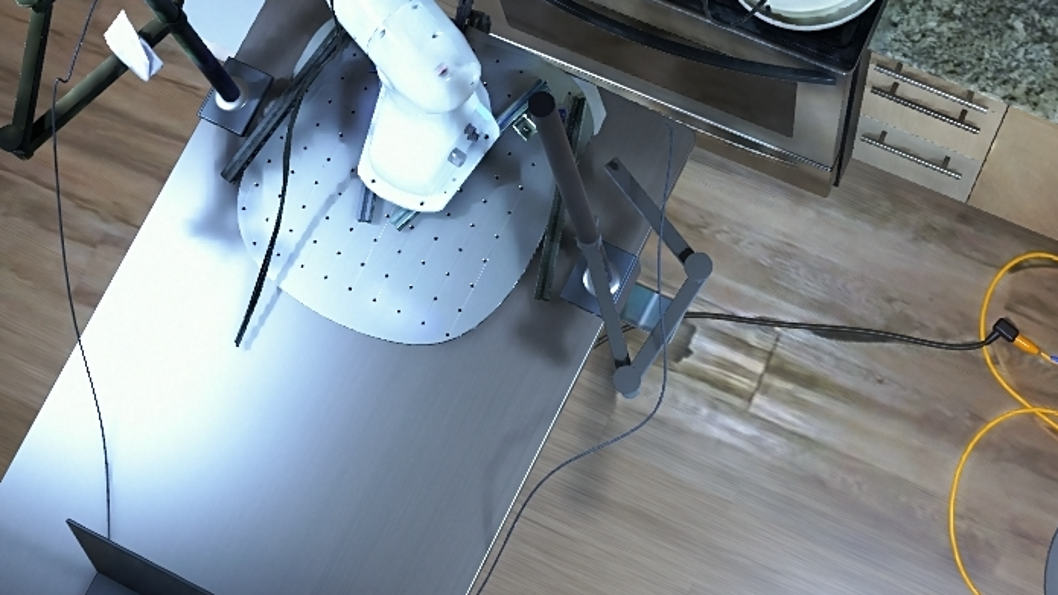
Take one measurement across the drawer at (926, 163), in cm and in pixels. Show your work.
Actual size ~ 24.4 cm
Edge pixels: (855, 135), (974, 182)
Size in the image = sqrt((974 - 855)**2 + (182 - 135)**2) = 128 px
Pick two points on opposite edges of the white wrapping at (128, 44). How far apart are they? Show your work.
Actual size ~ 8.8 cm
Edge pixels: (112, 23), (152, 75)
Size in the image = sqrt((152 - 112)**2 + (75 - 23)**2) = 66 px
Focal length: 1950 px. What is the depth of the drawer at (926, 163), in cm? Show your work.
Distance from the camera = focal length * actual size / size in the image = 1950 * 24.4 / 128 = 371.7 cm
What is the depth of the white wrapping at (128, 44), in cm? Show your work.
Distance from the camera = focal length * actual size / size in the image = 1950 * 8.8 / 66 = 260.0 cm
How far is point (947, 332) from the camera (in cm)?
394.2
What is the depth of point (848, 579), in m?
3.848
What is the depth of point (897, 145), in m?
3.726
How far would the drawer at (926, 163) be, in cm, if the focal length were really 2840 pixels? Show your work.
Distance from the camera = focal length * actual size / size in the image = 2840 * 24.4 / 128 = 541.4 cm
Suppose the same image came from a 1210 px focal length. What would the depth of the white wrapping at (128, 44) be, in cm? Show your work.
Distance from the camera = focal length * actual size / size in the image = 1210 * 8.8 / 66 = 161.3 cm
